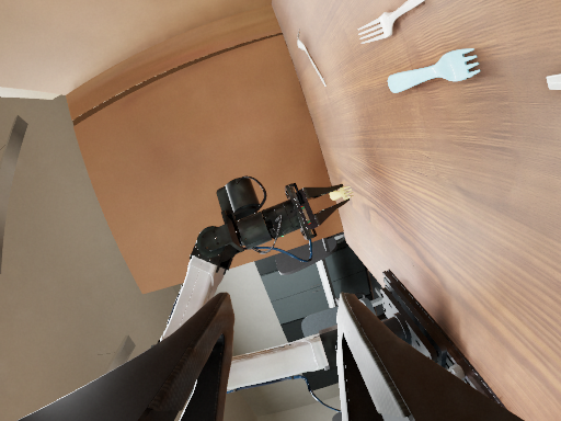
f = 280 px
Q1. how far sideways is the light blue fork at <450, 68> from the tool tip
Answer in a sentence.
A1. The off-center distance of the light blue fork at <450, 68> from the gripper centerline is 13.5 centimetres right.

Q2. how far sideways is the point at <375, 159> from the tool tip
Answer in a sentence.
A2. The off-center distance of the point at <375, 159> from the gripper centerline is 14.8 centimetres right.

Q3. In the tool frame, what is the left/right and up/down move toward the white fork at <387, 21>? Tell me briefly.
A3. Move 10.1 centimetres right and 15.2 centimetres up.

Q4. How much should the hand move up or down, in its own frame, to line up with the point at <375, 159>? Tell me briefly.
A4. Move 3.7 centimetres down.

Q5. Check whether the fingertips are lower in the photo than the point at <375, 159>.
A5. Yes.

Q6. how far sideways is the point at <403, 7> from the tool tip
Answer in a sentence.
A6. The off-center distance of the point at <403, 7> from the gripper centerline is 10.6 centimetres right.

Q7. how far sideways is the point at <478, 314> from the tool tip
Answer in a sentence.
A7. The off-center distance of the point at <478, 314> from the gripper centerline is 22.0 centimetres right.

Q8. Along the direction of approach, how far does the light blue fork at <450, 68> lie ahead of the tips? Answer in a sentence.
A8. The fingertips would draw level with the light blue fork at <450, 68> after a forward move of 14.5 centimetres.

